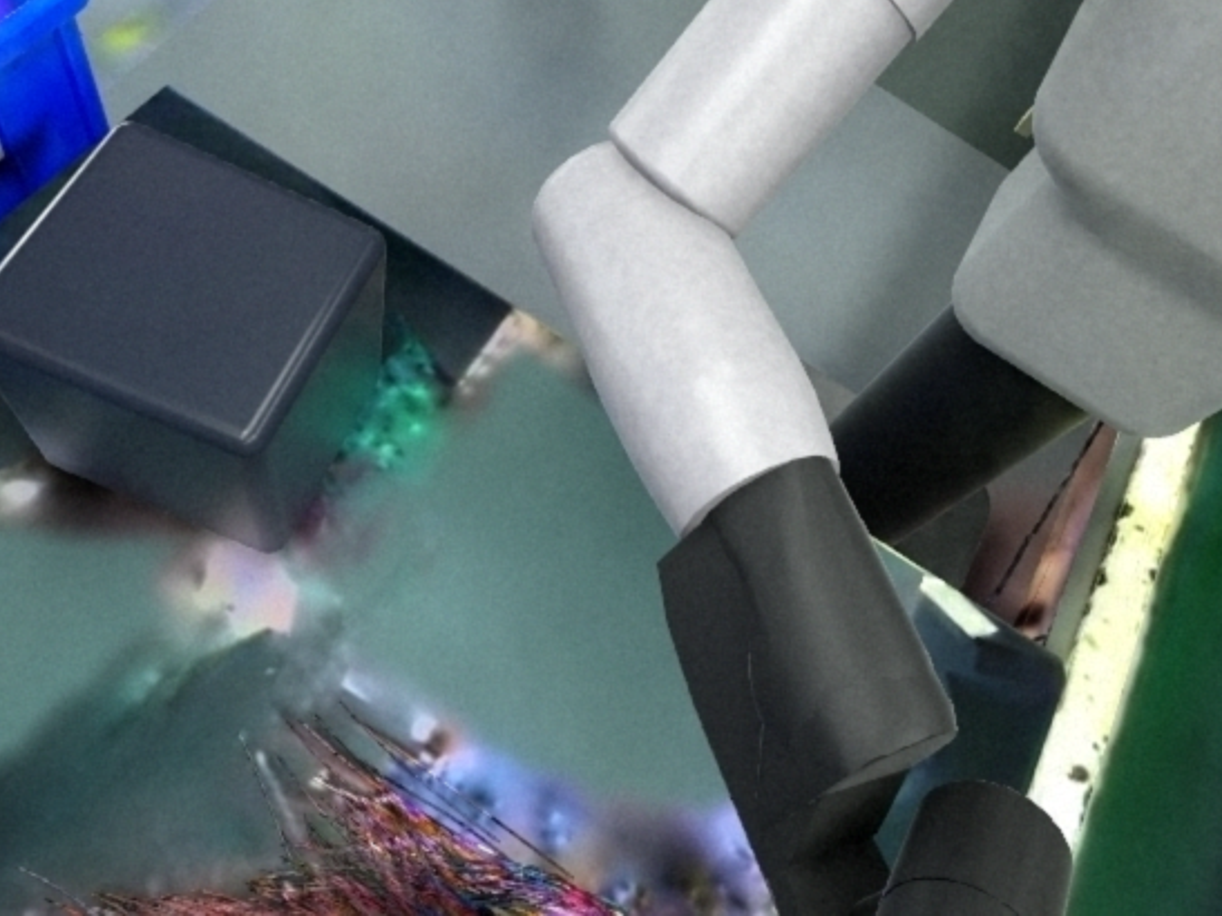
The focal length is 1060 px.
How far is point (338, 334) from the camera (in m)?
0.57
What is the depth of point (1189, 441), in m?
0.91
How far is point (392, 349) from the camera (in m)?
0.76
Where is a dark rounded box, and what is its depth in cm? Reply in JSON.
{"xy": [161, 354], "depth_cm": 52.2}
